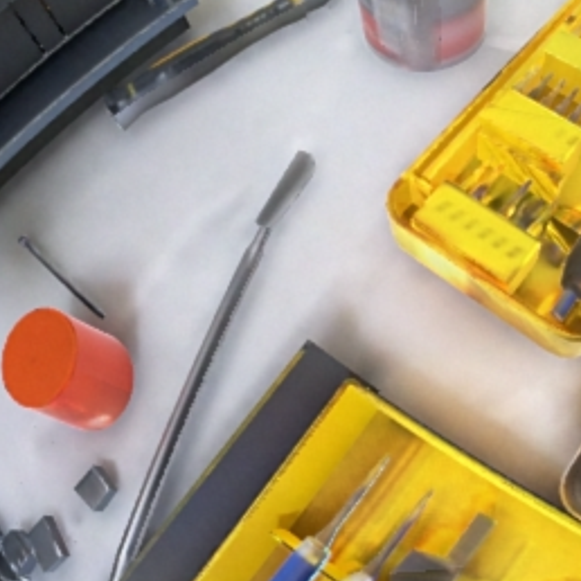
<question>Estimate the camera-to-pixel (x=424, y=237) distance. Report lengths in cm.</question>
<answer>16.8</answer>
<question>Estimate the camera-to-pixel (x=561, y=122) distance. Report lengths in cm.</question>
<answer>16.5</answer>
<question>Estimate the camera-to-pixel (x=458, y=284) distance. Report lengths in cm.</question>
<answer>17.5</answer>
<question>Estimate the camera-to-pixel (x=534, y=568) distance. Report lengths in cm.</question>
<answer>14.0</answer>
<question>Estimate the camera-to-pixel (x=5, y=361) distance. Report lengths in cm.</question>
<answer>17.5</answer>
